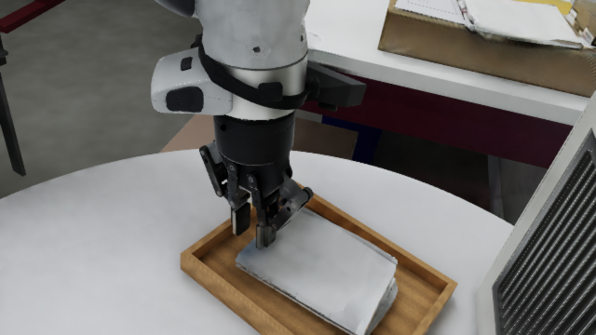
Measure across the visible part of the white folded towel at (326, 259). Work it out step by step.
Actual size ≈ 8.9 cm
Endpoints: (299, 304), (345, 229)
Size in pixels = √((345 - 299)² + (304 - 229)²) = 88 px
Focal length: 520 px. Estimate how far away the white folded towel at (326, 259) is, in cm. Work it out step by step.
Distance = focal length · actual size / size in pixels = 520 · 8.9 / 88 = 52.6 cm
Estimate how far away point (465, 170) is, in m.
2.01
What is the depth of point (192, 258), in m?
0.54
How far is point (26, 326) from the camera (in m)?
0.48
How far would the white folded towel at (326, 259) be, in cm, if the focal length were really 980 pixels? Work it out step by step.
Distance = focal length · actual size / size in pixels = 980 · 8.9 / 88 = 99.1 cm
